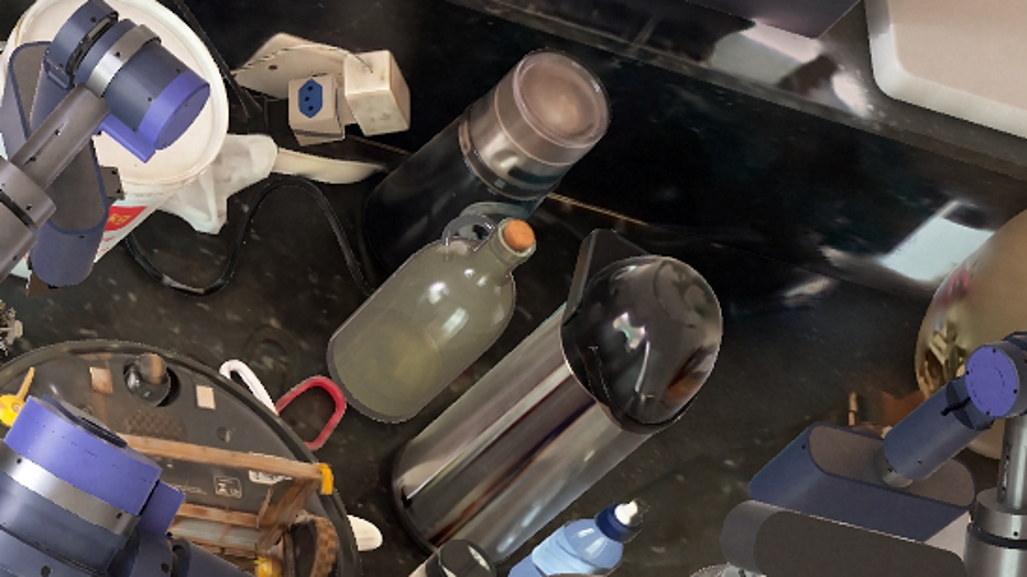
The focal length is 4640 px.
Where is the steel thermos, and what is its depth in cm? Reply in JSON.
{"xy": [473, 474], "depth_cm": 370.8}
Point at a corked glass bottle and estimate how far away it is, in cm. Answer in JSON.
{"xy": [467, 274], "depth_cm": 371.5}
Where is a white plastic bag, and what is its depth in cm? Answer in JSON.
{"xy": [214, 190], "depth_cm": 376.3}
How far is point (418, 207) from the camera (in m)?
3.862
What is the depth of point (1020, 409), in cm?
348.2
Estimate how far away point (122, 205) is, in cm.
360.3
